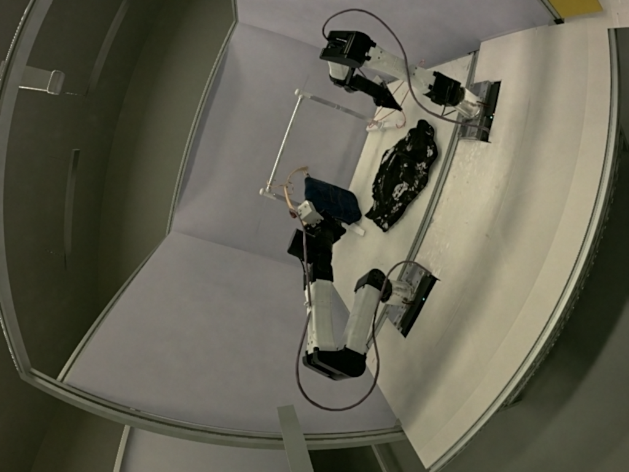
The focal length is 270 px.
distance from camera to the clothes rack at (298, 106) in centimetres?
111.1 cm
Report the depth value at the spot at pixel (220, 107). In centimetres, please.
124.1 cm
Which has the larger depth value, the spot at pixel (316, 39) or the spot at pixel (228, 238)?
the spot at pixel (228, 238)
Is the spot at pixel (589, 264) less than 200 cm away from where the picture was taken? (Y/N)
Y
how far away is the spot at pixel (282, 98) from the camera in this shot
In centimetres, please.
129.6 cm
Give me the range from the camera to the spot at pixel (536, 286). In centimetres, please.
40.8 cm
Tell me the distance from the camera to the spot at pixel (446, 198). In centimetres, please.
73.8 cm
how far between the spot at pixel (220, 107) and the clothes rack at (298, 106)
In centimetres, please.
44.6 cm
